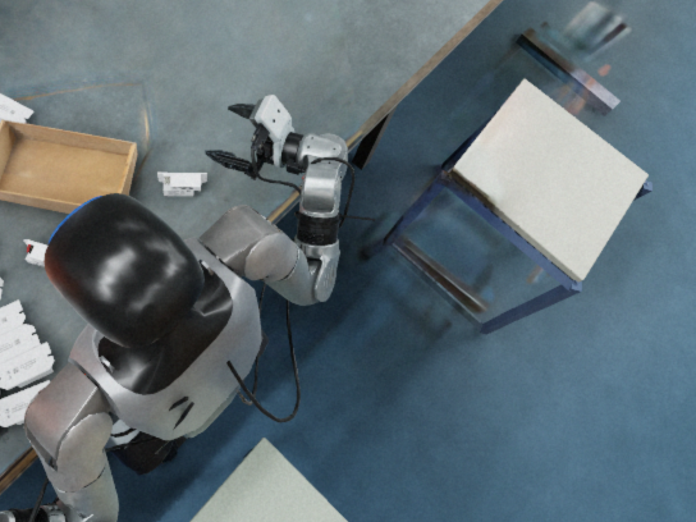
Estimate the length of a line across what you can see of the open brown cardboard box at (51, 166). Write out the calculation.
Real span: about 13.5 cm
Edges: (45, 208), (58, 129)
Span in the image = sqrt((58 - 45)^2 + (208 - 129)^2) = 80 px
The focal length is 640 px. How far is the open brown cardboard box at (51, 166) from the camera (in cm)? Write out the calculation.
Distance = focal length * real span / span in the image = 640 * 13.5 / 80 = 108.0 cm
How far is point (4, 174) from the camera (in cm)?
109.8
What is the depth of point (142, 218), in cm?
56.8
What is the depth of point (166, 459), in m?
1.601
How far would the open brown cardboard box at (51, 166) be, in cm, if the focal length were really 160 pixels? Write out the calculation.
Distance = focal length * real span / span in the image = 160 * 13.5 / 80 = 27.0 cm
